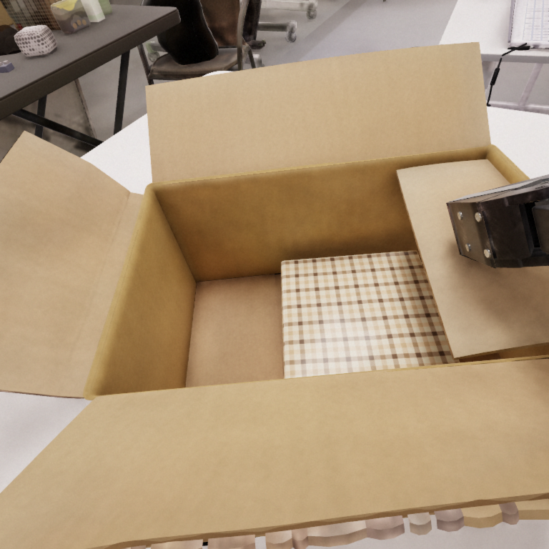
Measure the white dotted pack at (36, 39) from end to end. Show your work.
True size ≈ 9.6 cm
Opposite edges: (20, 48), (52, 32)
Size in pixels = √((52 − 20)² + (48 − 32)²) = 36 px
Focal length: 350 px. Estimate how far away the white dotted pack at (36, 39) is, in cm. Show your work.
Depth = focal length × true size / size in pixels = 350 × 9.6 / 36 = 93.3 cm
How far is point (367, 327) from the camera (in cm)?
22.1
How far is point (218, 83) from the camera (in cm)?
22.7
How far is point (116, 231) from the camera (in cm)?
19.2
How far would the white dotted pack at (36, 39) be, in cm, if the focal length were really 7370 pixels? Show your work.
Depth = focal length × true size / size in pixels = 7370 × 9.6 / 36 = 1965.3 cm
